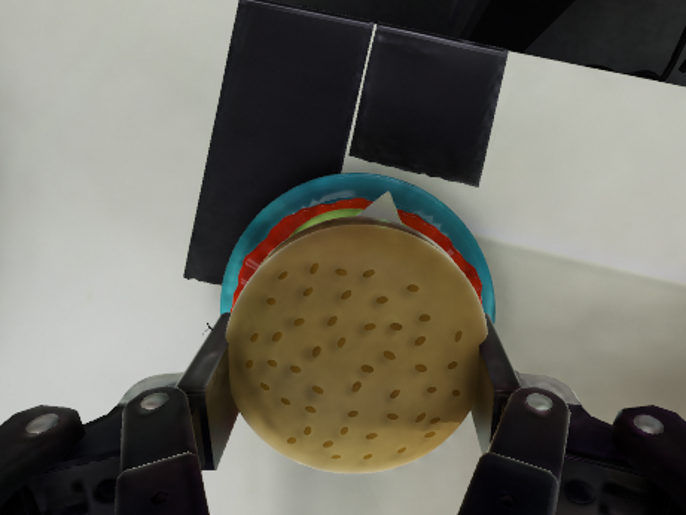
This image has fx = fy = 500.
For a 2 in opening, is the toy burger at [384, 314] narrow enough?
[a] No [b] Yes
Answer:
[a]
Find the depth of the toy burger at [384, 314].
[a] 2.3 in [b] 0.6 in [c] 1.1 in [d] 4.5 in
Answer:
[d]
